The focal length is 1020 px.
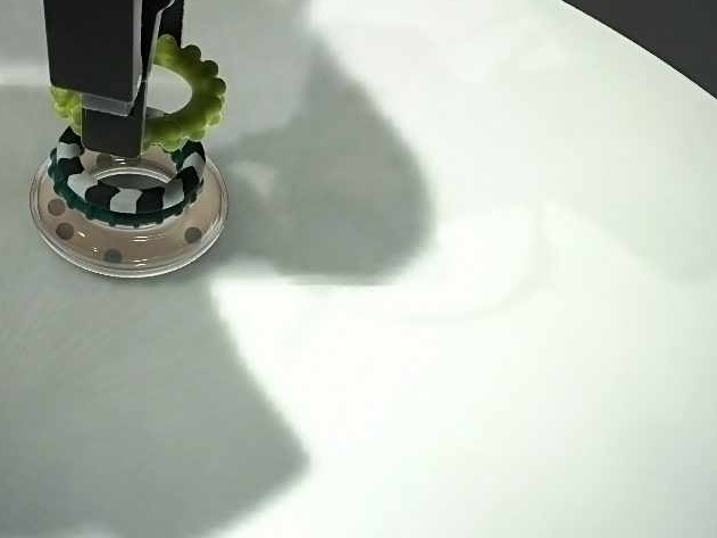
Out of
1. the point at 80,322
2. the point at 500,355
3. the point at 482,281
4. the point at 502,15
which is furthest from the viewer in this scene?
the point at 502,15

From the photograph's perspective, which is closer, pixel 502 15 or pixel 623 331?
pixel 623 331

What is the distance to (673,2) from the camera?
1.896 meters

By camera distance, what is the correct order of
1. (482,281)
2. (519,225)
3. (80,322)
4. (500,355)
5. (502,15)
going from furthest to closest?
(502,15) → (519,225) → (482,281) → (500,355) → (80,322)

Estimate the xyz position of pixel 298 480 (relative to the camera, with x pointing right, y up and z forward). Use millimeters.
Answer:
(-22, -78, 378)

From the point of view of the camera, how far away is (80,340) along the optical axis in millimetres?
403

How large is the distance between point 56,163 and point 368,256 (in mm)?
141

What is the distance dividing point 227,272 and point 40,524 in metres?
0.137

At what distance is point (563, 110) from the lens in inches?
22.14

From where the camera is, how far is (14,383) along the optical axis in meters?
0.385

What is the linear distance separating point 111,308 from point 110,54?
0.135 metres

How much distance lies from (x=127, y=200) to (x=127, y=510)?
0.121 m

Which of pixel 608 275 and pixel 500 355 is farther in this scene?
pixel 608 275

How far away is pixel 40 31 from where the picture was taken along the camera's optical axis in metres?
0.531

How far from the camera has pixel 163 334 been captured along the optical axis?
1.352ft

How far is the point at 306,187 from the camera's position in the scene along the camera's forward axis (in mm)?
486

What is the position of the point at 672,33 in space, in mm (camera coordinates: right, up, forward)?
(587, 440, 1922)

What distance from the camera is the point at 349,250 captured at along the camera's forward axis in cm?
46.2

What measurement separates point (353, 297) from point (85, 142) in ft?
0.437

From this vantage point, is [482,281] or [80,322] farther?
[482,281]

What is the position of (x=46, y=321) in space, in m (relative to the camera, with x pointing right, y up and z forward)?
(-0.125, -0.021, 0.407)

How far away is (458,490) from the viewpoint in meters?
0.387

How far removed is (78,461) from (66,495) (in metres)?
0.014
